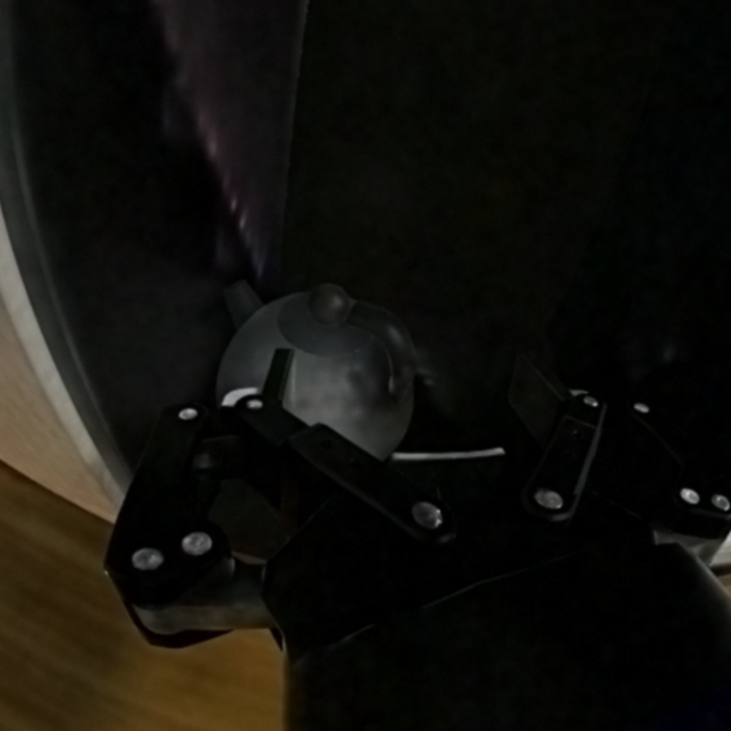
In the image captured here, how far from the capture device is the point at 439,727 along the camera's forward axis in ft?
0.095

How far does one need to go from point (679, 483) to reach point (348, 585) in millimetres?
81

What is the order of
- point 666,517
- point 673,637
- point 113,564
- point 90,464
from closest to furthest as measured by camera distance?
point 673,637 → point 113,564 → point 666,517 → point 90,464

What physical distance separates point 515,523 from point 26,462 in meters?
0.249

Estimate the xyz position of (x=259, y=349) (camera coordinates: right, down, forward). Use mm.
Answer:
(-56, -8, 221)

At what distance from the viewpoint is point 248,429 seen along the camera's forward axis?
0.104m

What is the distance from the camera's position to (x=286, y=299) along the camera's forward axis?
0.246 meters

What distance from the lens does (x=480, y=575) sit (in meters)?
0.068

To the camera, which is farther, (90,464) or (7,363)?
(90,464)

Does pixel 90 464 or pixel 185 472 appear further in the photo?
pixel 90 464

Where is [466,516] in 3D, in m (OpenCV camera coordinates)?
(0.020, 0.031, 0.081)

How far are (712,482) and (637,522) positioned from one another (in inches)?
1.14

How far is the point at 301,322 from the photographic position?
22.6cm

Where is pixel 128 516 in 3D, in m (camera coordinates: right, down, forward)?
(-0.044, 0.030, 0.069)

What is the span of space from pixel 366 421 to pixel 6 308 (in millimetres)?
173

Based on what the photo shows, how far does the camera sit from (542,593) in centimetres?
3.8

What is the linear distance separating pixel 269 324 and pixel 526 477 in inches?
6.70

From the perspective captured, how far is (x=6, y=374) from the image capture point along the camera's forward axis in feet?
0.387

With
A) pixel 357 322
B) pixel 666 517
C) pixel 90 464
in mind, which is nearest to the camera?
pixel 666 517

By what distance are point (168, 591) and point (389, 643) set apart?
4.2 cm

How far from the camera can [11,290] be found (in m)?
0.090

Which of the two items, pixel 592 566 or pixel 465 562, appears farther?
pixel 465 562

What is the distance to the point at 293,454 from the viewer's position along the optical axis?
0.297 ft
